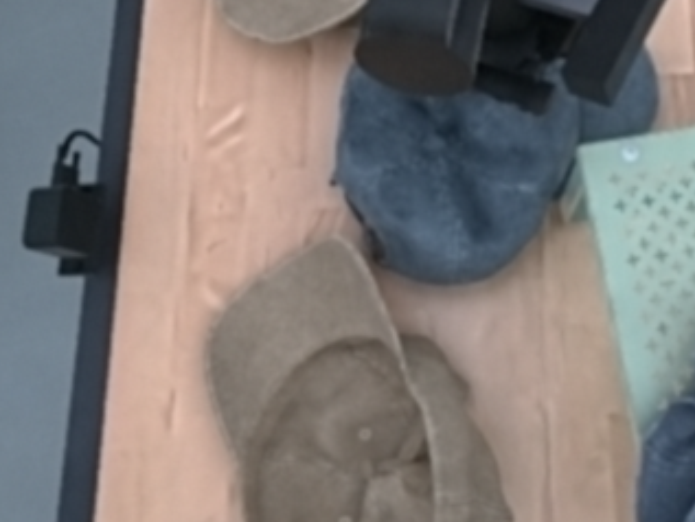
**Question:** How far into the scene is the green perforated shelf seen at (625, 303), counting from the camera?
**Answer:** 39.7 cm.

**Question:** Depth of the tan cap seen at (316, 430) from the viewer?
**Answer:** 55.5 cm.

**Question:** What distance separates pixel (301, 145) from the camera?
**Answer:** 61.0 cm.

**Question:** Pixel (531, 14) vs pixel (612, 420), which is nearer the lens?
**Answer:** Pixel (531, 14).

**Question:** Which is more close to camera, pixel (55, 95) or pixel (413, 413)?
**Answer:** Pixel (413, 413).

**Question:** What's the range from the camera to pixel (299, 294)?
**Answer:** 57.8 cm.

